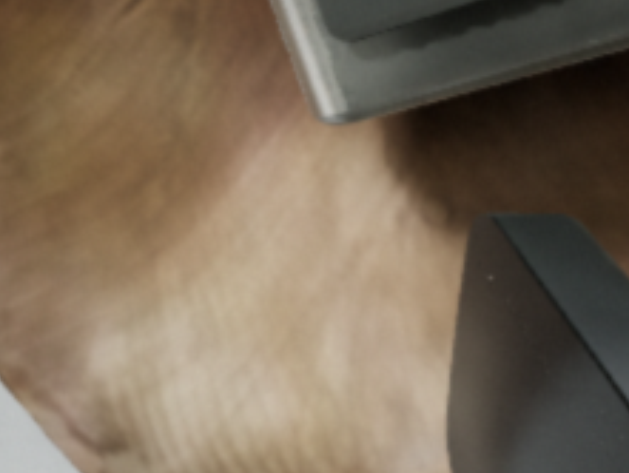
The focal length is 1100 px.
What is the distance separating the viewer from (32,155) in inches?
5.96

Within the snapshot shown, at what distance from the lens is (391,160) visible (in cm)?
14.4

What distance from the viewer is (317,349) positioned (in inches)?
5.67

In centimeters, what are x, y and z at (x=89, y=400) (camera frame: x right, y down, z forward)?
(-3.1, 2.2, 14.9)

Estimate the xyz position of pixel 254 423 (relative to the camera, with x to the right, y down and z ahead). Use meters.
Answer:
(-0.008, 0.024, 0.144)

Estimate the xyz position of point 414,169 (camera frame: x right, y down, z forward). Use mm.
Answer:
(12, -9, 143)

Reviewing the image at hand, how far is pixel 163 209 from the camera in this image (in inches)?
5.94

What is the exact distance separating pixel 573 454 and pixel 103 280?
9.8 cm

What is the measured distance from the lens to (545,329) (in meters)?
0.07

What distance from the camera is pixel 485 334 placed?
0.250ft

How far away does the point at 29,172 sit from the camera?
151mm

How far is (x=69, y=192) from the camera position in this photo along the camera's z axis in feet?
0.50

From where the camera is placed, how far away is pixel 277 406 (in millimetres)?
143
